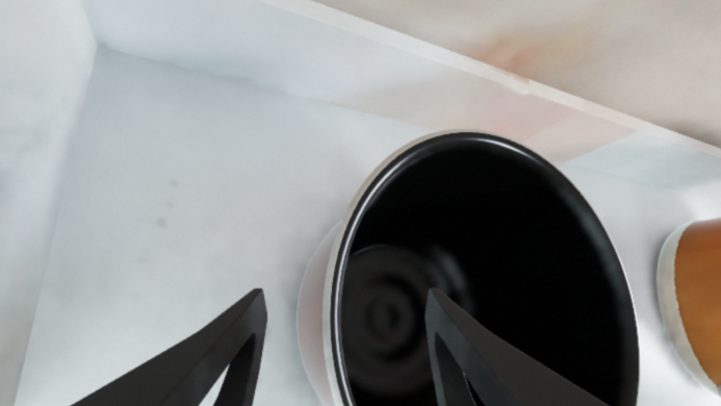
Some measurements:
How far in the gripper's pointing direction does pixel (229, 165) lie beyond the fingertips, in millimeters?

194 millimeters.

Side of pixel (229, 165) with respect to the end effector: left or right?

Left.

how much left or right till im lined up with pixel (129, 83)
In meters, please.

Left 0.176 meters.

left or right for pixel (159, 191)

Left.

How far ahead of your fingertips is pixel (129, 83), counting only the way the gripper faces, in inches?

8.3 inches.

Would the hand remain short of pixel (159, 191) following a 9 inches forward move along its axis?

No.

